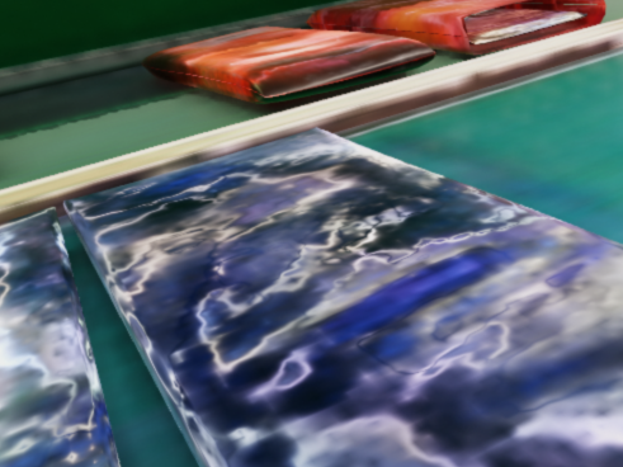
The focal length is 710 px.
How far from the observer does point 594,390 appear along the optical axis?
0.09 metres

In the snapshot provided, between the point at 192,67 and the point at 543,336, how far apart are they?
1.065 ft

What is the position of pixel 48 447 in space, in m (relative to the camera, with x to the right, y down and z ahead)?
(-0.033, 0.028, 0.096)

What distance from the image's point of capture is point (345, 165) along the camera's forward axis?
0.646 ft

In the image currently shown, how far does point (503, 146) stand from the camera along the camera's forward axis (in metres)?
0.22

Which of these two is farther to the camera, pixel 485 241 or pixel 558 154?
pixel 558 154

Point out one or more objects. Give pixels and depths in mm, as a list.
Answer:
- red streaked sleeve [305,64]: 333 mm

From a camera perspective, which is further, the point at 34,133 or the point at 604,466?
the point at 34,133

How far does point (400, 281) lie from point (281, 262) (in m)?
0.03

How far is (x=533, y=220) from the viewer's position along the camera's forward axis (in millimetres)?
138

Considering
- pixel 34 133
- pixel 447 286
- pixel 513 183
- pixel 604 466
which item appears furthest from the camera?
pixel 34 133

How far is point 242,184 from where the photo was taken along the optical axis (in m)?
0.20

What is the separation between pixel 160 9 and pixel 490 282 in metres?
0.55

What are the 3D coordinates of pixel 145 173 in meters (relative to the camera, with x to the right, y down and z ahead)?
(-0.052, -0.019, 0.244)

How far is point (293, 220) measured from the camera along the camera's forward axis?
0.17 meters

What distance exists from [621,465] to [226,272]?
0.297 feet

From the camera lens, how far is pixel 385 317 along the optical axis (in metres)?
0.12

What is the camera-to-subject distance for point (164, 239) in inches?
6.70
